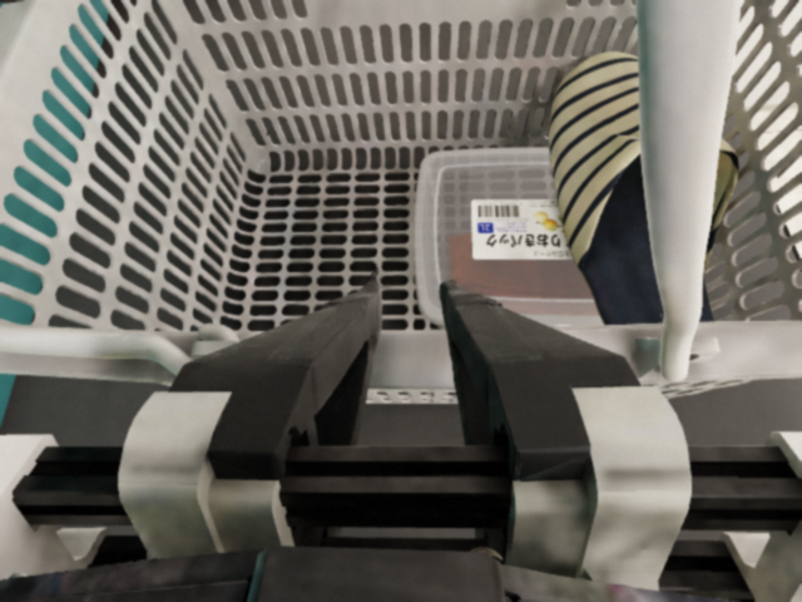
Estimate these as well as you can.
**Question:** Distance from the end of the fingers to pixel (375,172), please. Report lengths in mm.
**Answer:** about 370 millimetres

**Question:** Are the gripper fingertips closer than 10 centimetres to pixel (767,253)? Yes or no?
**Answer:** no

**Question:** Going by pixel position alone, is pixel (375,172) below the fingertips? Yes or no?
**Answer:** no

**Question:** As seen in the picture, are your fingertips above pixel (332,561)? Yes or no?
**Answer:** yes

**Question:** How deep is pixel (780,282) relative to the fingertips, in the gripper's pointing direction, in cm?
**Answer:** about 25.3 centimetres

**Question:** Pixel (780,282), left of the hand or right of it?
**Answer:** right

